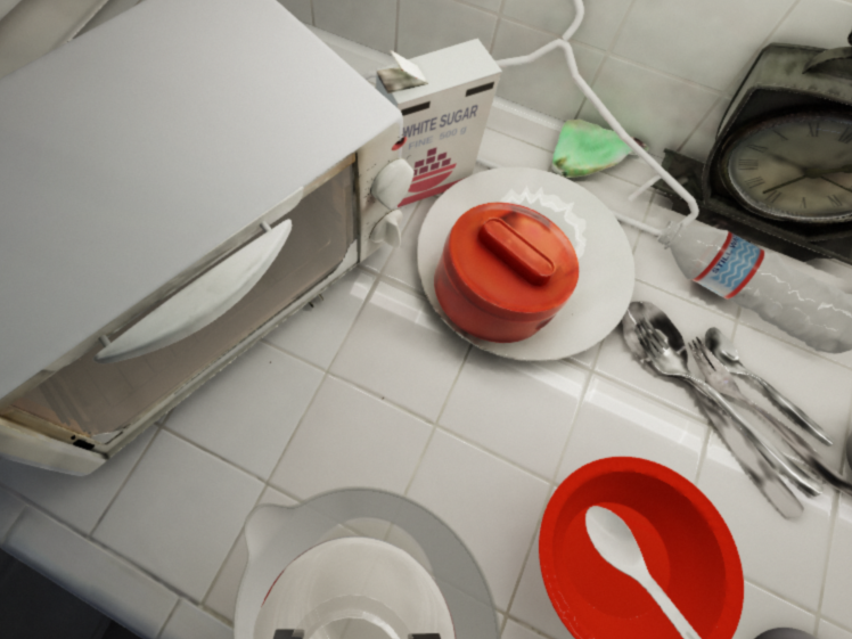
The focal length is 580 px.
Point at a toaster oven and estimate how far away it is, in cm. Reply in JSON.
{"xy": [99, 242], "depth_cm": 36.6}
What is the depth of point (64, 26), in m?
0.714
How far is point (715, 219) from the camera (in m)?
0.594
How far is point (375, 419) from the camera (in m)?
0.524
